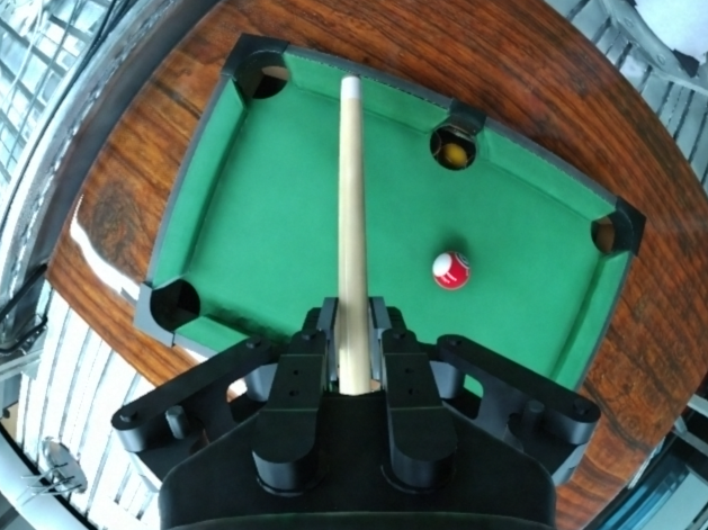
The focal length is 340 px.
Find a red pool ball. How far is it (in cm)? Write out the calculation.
Pixel: (449, 267)
Edges: (451, 250), (451, 288)
Size in the image = 288 − 250 = 38 px
Physical size ≈ 2.4 cm
Depth = focal length × physical size / size in the image = 340 × 2.4 / 38 = 21.5 cm
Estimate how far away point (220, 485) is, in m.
0.054
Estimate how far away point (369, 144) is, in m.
0.216
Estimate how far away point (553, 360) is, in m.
0.247
